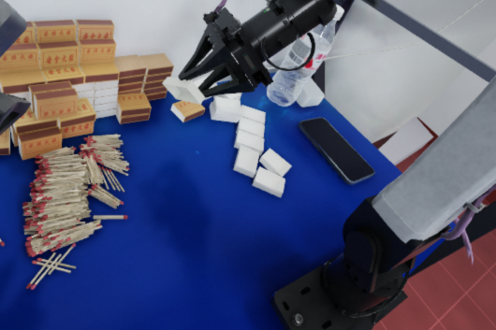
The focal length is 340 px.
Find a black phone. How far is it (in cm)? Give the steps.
Location: (333, 145)
Opposite edges: (306, 119), (363, 180)
Apparent size = √((363 - 306)² + (180 - 119)²) = 83 px
Physical size ≈ 16.1 cm
Distance = focal length × physical size / apparent size = 340 × 16.1 / 83 = 66.0 cm
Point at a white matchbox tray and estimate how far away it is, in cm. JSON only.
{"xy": [180, 88], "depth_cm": 48.3}
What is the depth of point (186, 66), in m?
0.45
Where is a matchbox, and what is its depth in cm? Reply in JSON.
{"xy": [30, 144], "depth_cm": 44.1}
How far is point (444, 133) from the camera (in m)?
0.29
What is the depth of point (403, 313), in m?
1.54
